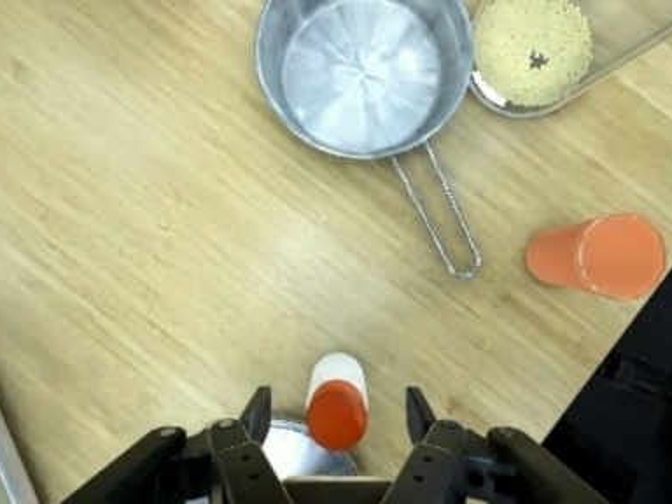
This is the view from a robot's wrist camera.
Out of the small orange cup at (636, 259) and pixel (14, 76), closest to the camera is the small orange cup at (636, 259).
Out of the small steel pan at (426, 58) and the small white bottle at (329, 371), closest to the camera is the small white bottle.
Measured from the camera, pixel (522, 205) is 20 centimeters away.
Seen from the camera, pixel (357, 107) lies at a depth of 20 centimeters.
